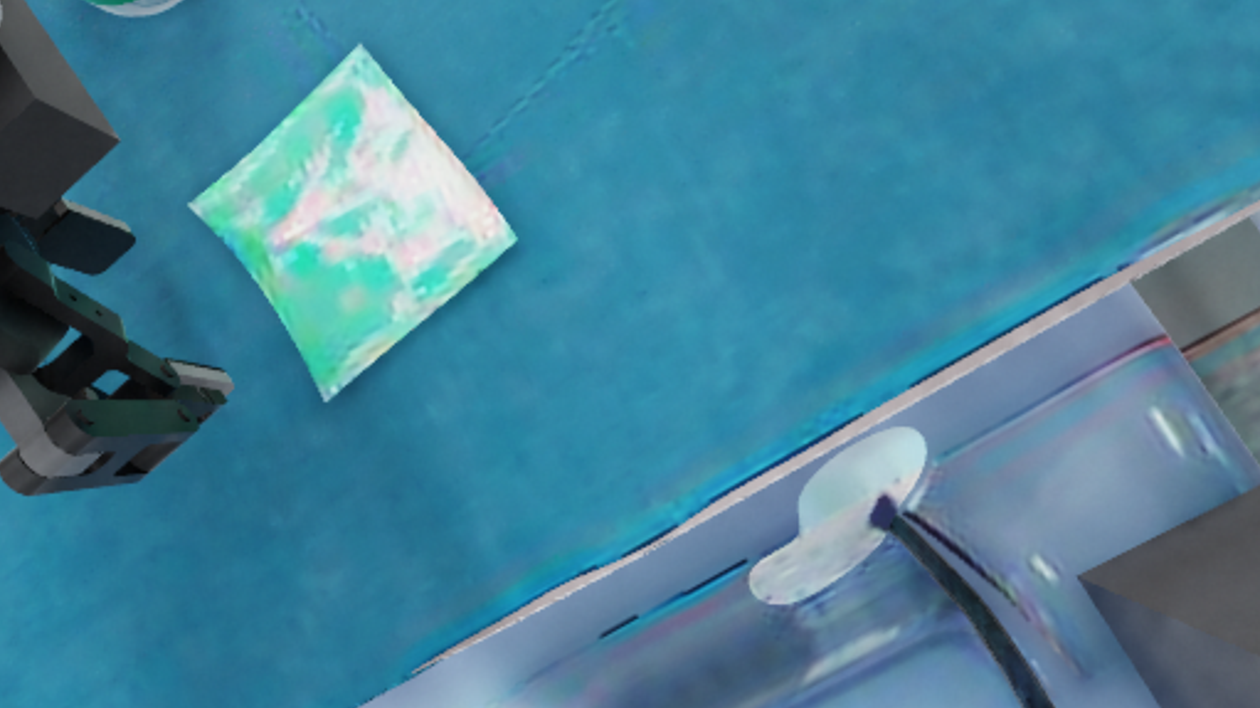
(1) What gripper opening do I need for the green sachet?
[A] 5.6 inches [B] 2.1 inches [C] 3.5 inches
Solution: [C] 3.5 inches
